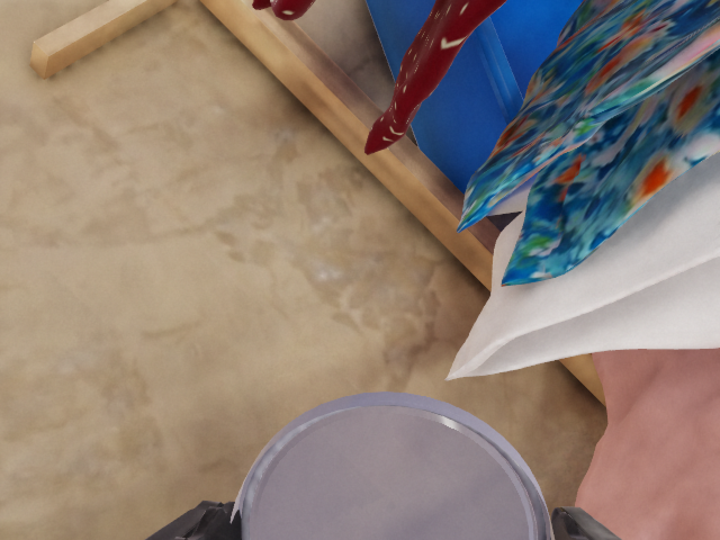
Between the spot at 330,285 and the dark red dotted garment located at 448,28, the distance is 27 cm.
The nearer to the camera, of the dark red dotted garment located at 448,28 and the spot at 330,285, is the dark red dotted garment located at 448,28.
The segment joining the spot at 539,435 and the spot at 387,111 has a length of 31 cm.
In this photo, of the spot at 387,111 and the spot at 298,142, the one closer to the camera is the spot at 387,111.
Comparing the spot at 39,24 and the spot at 602,532, the smaller distance from the camera belongs to the spot at 602,532.
A string stretched from the spot at 602,532 to the spot at 39,24 would measure 44 cm.
The straight-line distance between the spot at 298,142 and the spot at 213,192 is 8 cm.
Seen from the camera, the spot at 213,192 lies at a depth of 45 cm.
